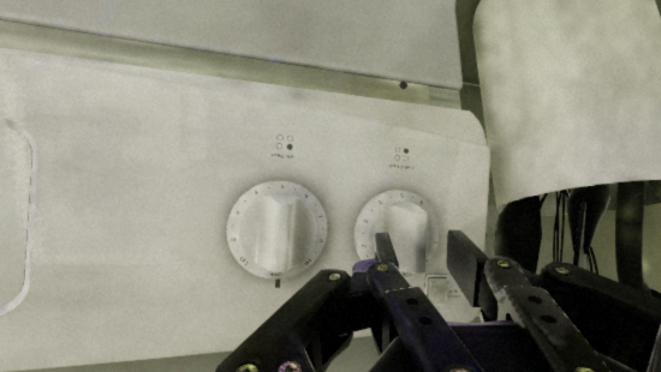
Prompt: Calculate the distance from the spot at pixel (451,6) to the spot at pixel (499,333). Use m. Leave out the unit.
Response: 0.272

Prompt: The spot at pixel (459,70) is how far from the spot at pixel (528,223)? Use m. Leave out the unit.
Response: 0.132

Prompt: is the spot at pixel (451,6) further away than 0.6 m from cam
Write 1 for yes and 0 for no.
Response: 0

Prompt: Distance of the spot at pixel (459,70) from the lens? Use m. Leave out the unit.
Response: 0.251

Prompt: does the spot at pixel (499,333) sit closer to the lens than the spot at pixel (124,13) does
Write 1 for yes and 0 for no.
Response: 1

